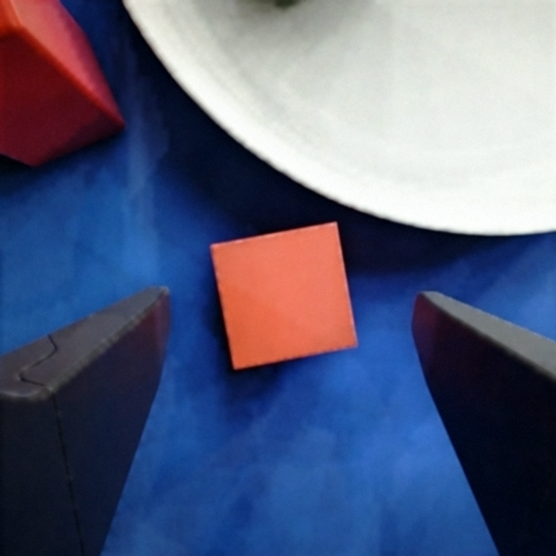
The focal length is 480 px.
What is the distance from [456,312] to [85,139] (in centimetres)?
10.5

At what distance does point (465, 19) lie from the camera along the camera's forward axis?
0.442 ft

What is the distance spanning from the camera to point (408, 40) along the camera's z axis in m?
0.134

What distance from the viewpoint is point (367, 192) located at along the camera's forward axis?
12.5cm

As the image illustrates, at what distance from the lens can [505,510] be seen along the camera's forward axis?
0.252 feet

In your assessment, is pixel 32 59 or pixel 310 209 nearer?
pixel 32 59

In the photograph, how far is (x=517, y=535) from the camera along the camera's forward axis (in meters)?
0.074

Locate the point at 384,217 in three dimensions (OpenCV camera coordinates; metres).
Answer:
(0.025, -0.014, 0.113)

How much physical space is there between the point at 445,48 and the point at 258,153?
0.068 meters

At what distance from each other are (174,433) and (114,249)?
5.7 cm

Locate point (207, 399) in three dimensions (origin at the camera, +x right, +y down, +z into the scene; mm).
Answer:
(-21, 36, 141)

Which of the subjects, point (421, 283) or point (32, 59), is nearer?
point (32, 59)

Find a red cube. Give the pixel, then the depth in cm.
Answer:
[276, 316], 11.4 cm

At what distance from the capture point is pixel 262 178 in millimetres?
138

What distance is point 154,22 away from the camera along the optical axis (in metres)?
0.115

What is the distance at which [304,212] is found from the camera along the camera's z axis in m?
0.139

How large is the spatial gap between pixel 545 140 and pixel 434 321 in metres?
0.077

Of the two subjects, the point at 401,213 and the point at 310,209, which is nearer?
the point at 401,213
